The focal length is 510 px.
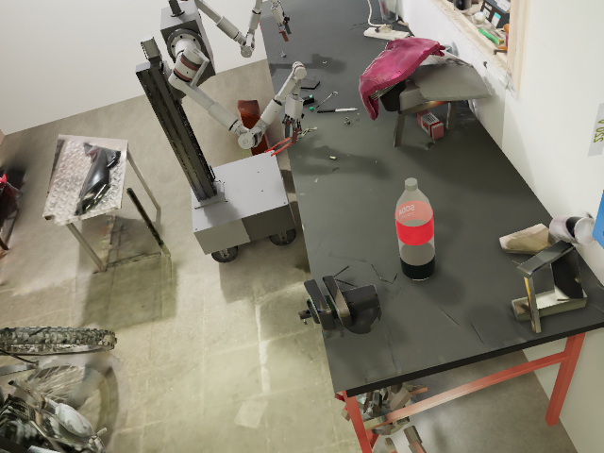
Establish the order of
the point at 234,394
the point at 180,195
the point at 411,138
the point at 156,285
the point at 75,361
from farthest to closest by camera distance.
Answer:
the point at 180,195 > the point at 156,285 > the point at 75,361 > the point at 234,394 > the point at 411,138

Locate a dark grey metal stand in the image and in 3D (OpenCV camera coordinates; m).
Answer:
(411, 109), at (0.441, -0.468, 2.036)

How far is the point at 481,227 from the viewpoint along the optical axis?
1730 millimetres

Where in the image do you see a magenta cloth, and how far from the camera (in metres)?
(385, 69), 1.886 metres

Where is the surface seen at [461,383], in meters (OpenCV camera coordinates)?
(0.727, 0.719, 2.319)

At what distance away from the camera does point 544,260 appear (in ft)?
4.534

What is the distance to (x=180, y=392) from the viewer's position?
260.6cm

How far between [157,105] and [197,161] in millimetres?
380

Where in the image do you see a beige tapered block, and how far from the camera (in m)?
(526,240), 1.618 m

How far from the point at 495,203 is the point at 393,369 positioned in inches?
29.18

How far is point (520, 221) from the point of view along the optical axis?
1.713m

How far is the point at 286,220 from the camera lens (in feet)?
9.591

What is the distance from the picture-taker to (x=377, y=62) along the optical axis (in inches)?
76.74

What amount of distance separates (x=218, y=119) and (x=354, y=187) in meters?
0.644

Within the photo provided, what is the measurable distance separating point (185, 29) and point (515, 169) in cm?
149.2

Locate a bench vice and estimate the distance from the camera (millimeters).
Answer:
[362, 301], 1514 millimeters

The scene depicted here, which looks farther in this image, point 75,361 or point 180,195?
point 180,195

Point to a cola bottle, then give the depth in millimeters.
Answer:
(411, 247), 1515 millimeters

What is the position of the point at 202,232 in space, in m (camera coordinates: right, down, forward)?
(-0.562, 0.035, 2.864)

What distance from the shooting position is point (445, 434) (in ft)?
7.141

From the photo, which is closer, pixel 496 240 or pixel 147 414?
pixel 496 240

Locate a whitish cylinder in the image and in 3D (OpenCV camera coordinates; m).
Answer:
[561,229], at (0.758, 0.010, 1.484)

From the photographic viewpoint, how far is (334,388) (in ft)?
4.705
